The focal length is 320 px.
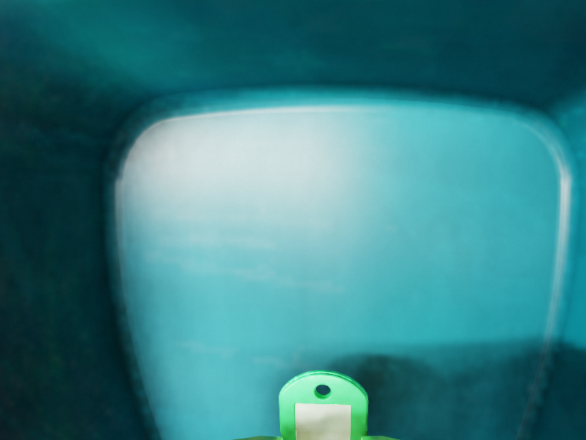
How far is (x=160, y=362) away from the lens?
9.3 centimetres

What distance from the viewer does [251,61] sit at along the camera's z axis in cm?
6.4

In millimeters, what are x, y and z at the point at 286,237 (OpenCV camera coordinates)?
(-2, 5, 84)

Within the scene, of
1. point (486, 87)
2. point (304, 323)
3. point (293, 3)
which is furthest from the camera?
point (304, 323)

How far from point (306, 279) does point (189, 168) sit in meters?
0.045

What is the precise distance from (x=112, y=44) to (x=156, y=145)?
0.038m

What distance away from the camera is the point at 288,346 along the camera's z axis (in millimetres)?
87

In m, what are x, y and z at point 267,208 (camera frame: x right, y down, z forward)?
(-0.007, -0.003, 0.084)

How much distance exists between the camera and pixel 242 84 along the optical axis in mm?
77

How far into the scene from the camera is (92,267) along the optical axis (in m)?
0.083

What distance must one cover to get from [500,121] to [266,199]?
0.069 meters

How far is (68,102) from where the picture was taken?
0.062 m

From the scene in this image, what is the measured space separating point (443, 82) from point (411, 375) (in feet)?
0.272

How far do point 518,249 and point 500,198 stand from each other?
0.054 feet

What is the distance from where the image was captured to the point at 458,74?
6.1 centimetres

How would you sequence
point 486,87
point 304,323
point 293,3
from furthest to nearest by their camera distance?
point 304,323
point 486,87
point 293,3

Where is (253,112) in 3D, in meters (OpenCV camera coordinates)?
(-0.011, -0.029, 0.082)

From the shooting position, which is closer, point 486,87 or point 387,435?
point 486,87

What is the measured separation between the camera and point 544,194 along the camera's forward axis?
73mm

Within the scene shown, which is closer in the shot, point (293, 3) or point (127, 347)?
point (293, 3)

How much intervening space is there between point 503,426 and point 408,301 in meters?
0.069

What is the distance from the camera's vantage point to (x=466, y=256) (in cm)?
7.8

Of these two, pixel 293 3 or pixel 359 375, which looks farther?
pixel 359 375
